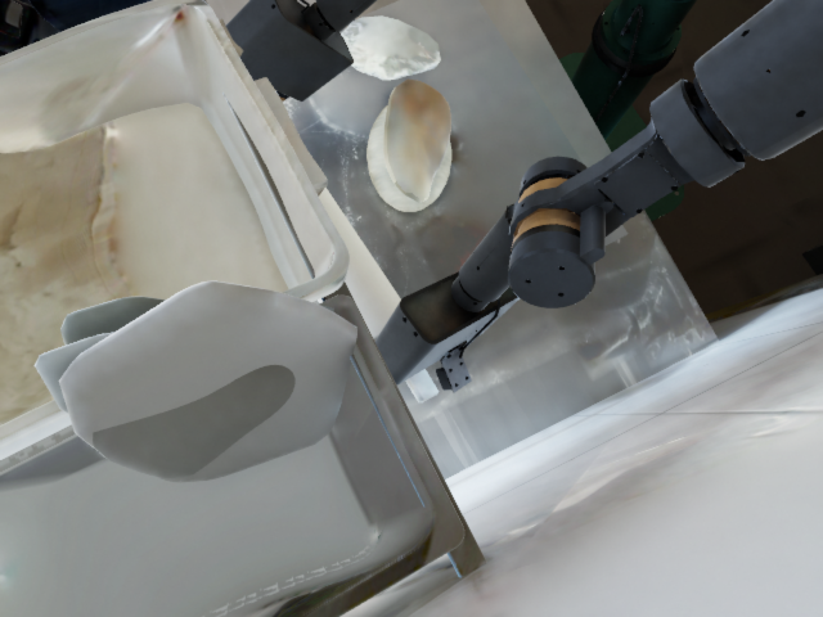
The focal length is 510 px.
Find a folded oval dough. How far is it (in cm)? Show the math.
Location: (412, 125)
Opposite edges: (406, 195), (424, 83)
Size in the image = √((424 - 406)² + (195 - 83)²) = 113 px
True size ≈ 15.0 cm
Distance = focal length × true size / size in the image = 510 × 15.0 / 113 = 67.7 cm
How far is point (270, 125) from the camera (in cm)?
28.4
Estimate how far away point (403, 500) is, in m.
0.29
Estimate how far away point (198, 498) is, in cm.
33.8
